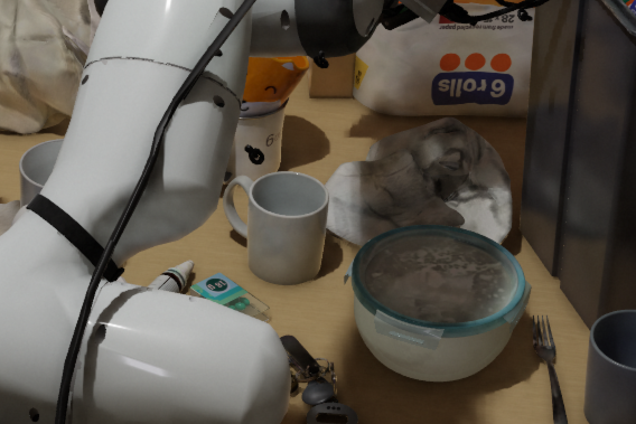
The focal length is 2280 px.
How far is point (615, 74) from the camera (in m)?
2.004
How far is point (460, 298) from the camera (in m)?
2.073
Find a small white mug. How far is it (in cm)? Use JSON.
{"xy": [300, 218], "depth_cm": 215.4}
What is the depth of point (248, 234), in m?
2.200
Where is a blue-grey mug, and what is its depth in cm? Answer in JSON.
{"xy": [625, 394], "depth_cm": 199.7}
